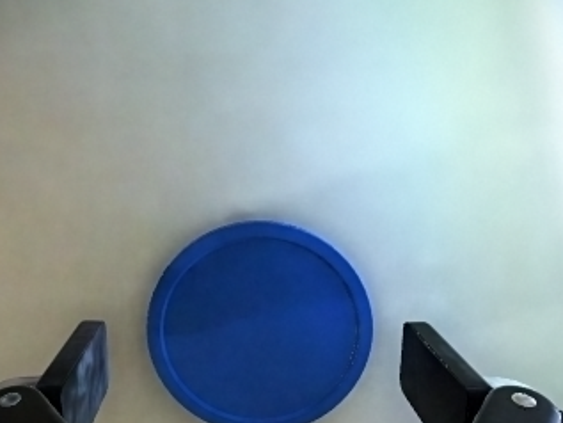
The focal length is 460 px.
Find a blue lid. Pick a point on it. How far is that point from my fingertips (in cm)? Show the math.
Where the fingertips would meet: at (252, 334), depth ≈ 14.9 cm
Blue lid: at (295, 342), depth ≈ 15.5 cm
Forward = object depth - fingertip depth = 15.5 - 14.9 = 0.6 cm
Right of the fingertips ≈ 1.5 cm
Down from the fingertips ≈ 0.4 cm
Distance = √(forward² + right² + down²) = √(0.6² + 1.5² + 0.4²) = 1.7 cm
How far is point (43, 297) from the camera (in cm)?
15.5
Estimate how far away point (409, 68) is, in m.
0.140
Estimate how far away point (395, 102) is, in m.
0.142
